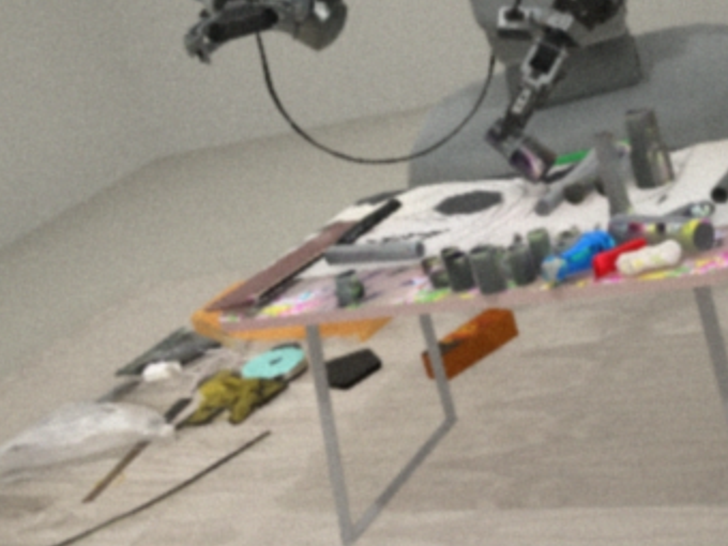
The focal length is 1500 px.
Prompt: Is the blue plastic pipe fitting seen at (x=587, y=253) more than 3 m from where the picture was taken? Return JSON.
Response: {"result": false}

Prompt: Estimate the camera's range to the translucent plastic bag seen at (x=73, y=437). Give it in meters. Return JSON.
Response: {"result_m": 2.21}

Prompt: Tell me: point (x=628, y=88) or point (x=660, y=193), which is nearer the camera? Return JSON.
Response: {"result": "point (x=660, y=193)"}

